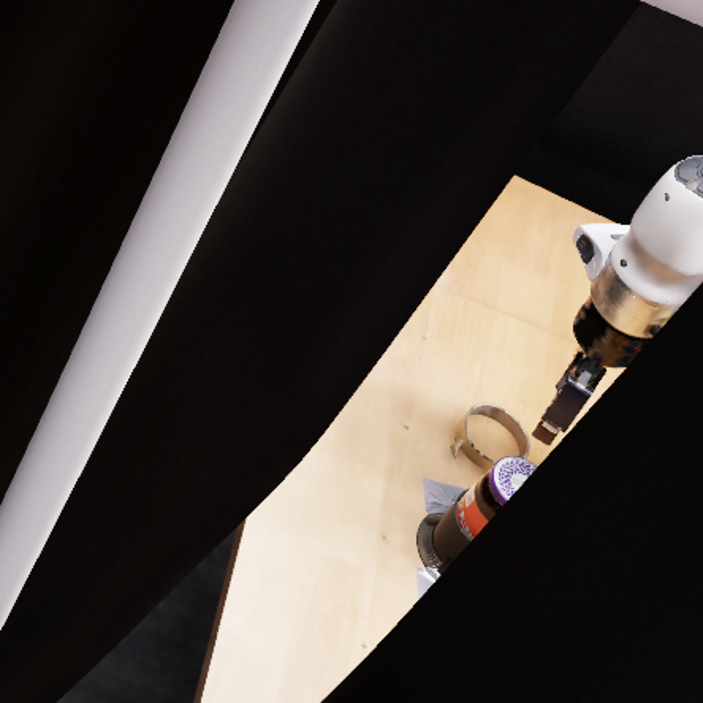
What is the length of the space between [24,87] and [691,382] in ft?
1.249

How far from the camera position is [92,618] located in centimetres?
164.5

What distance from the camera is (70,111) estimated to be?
1112 millimetres

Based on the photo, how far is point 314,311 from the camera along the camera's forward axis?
1.494 meters

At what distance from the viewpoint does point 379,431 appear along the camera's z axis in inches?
93.51

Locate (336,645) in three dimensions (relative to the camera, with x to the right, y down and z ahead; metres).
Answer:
(-0.015, 0.290, 2.185)

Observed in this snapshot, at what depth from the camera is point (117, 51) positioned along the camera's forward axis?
3.562 feet

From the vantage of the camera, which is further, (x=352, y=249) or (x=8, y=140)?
(x=352, y=249)

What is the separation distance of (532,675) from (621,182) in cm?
156.0

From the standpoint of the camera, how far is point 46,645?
1.681 m

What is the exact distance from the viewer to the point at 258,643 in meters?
2.146

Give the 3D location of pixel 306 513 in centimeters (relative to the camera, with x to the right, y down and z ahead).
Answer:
(-4.6, 16.6, 226.6)

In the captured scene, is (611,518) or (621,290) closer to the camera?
(611,518)

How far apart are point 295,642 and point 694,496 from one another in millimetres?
1012

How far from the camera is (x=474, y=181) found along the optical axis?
1323mm

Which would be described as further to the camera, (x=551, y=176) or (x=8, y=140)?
(x=551, y=176)

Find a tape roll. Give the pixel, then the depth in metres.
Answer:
(467, 444), 2.394 metres

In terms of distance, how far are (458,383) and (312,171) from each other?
1.016 m
